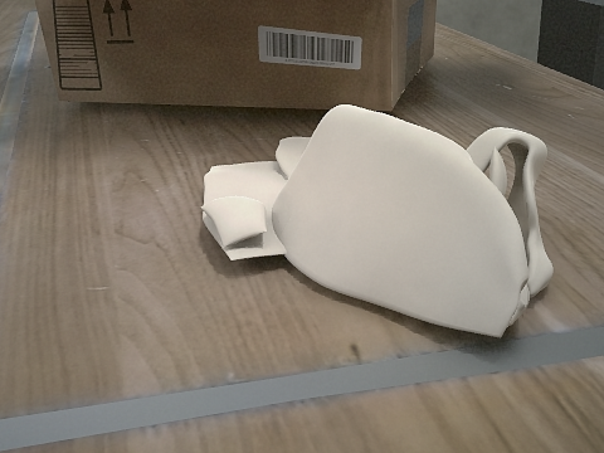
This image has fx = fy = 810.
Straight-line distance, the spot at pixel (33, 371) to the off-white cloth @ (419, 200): 16.8 cm.
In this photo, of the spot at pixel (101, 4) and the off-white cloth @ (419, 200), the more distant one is the spot at pixel (101, 4).
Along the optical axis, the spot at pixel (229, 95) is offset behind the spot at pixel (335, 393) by 32.3 cm.
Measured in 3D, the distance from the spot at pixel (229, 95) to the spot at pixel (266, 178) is 15.8 cm.
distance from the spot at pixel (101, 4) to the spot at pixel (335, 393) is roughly 42.8 cm
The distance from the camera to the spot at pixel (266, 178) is 47.5 cm.
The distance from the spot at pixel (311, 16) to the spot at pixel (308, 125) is 7.7 cm.
